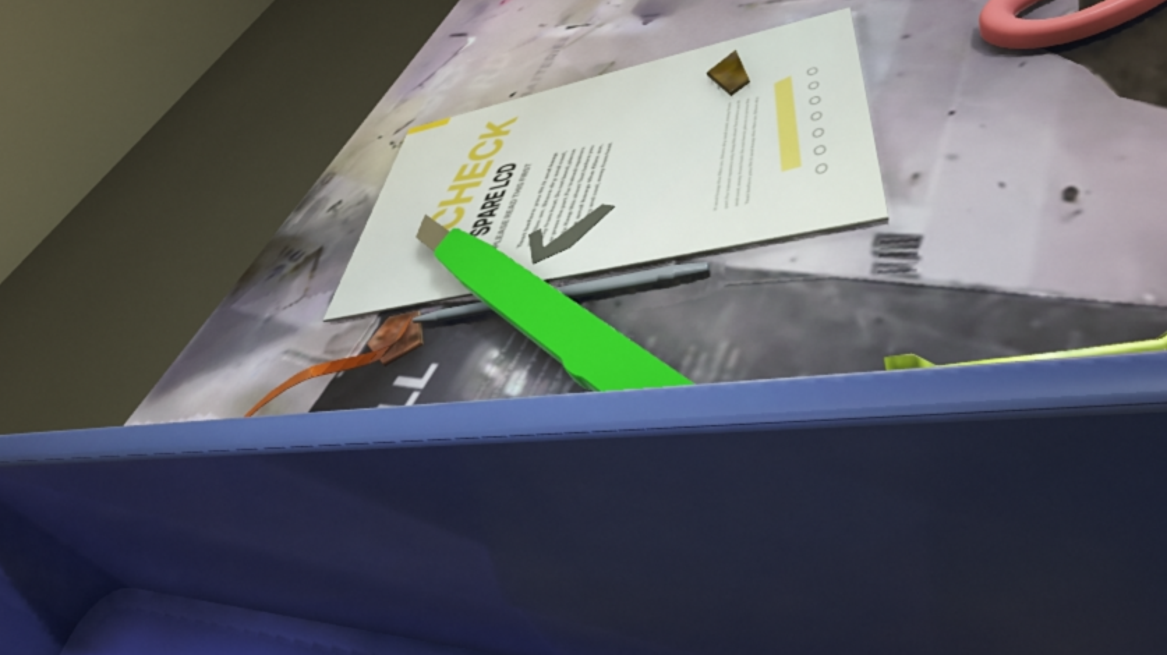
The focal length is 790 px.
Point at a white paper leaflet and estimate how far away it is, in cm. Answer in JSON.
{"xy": [543, 197], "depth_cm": 28.3}
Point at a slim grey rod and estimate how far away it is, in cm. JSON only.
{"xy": [566, 290], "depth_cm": 24.3}
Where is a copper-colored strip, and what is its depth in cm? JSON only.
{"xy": [386, 340], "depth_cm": 26.5}
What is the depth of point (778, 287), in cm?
21.8
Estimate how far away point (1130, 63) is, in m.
0.22
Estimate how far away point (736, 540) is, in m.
0.13
